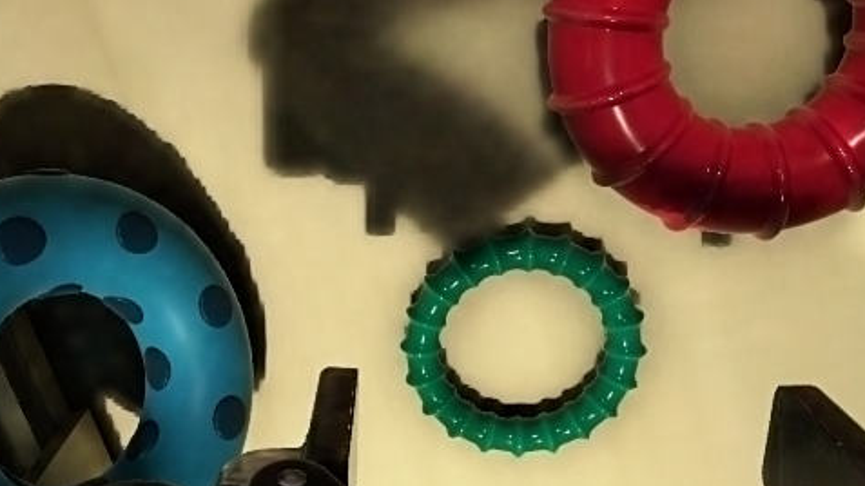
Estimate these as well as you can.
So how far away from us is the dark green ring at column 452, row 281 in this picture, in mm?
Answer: 217 millimeters
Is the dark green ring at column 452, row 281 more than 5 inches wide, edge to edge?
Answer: no
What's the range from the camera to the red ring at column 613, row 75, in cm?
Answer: 18.4 centimeters
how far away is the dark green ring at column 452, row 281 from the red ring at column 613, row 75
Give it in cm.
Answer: 6.4 centimeters
